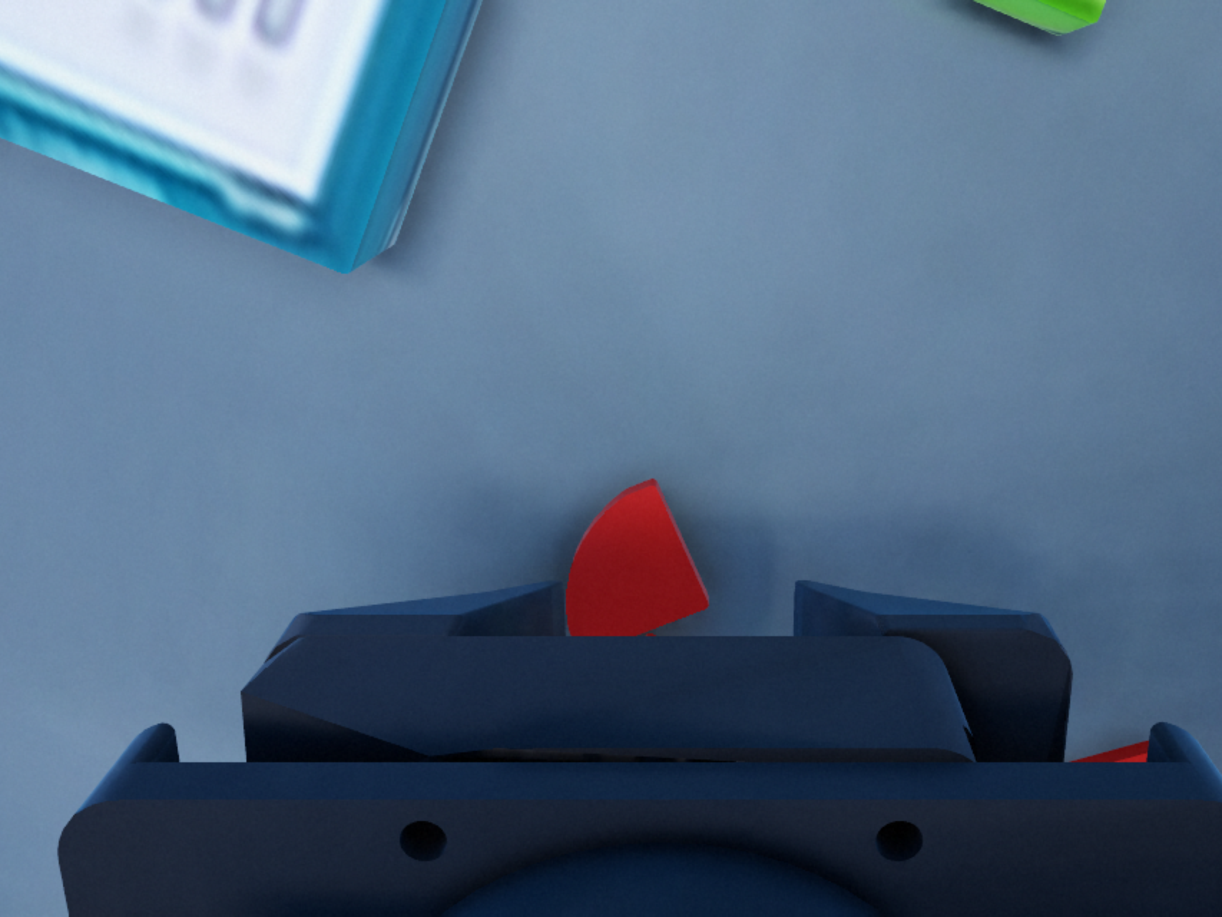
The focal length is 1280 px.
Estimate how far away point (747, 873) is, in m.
0.10
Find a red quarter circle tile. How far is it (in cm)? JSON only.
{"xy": [633, 558], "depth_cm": 22.4}
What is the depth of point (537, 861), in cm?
10.8
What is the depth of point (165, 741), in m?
0.12
